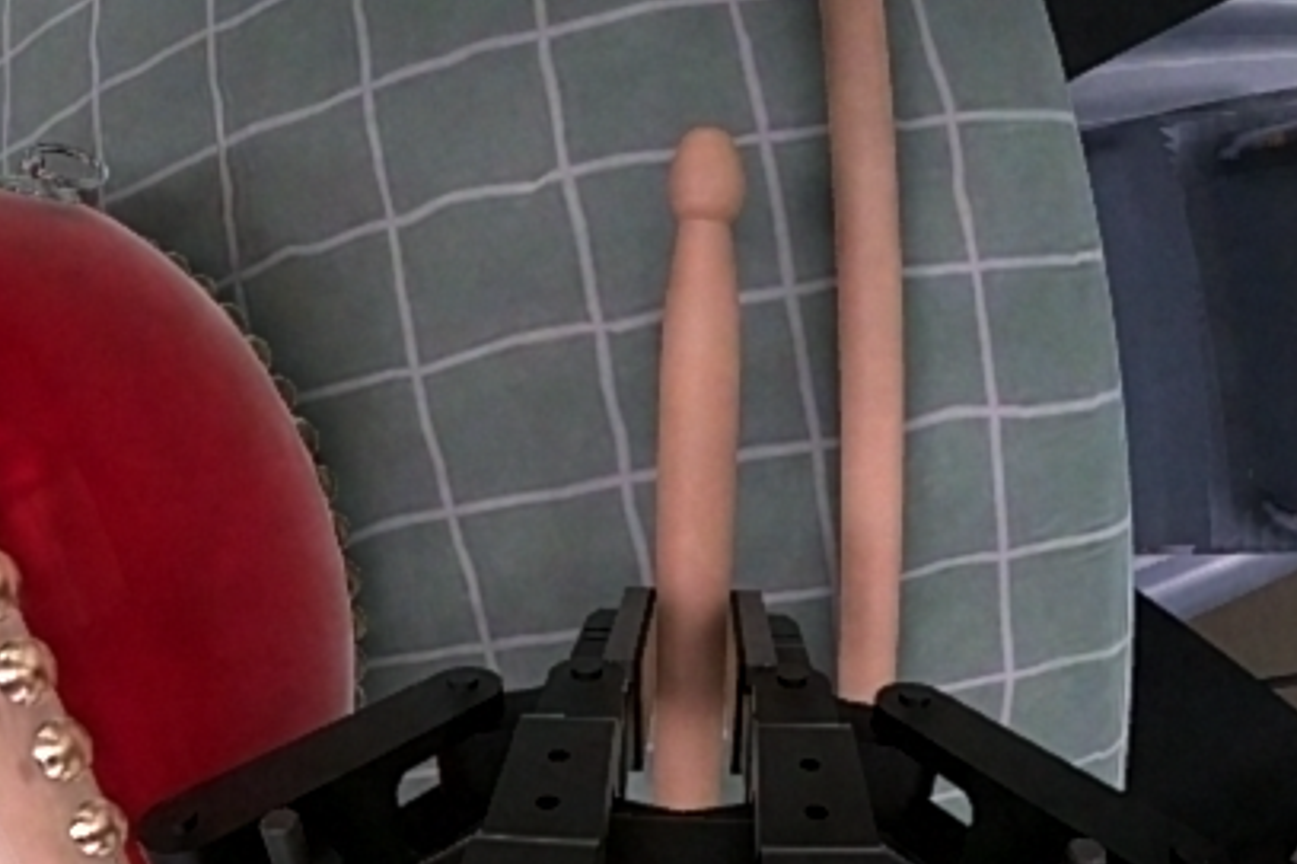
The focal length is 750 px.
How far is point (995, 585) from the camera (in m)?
0.198
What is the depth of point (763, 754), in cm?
8.4
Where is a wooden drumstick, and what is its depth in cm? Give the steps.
Position in the image: (689, 473)
Opposite edges: (656, 467), (735, 470)
Size in pixels = sqrt((735 - 656)**2 + (470 - 467)**2) = 79 px
Actual size ~ 1.5 cm
Distance = focal length * actual size / size in pixels = 750 * 1.5 / 79 = 14.2 cm
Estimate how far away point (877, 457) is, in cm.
17.2
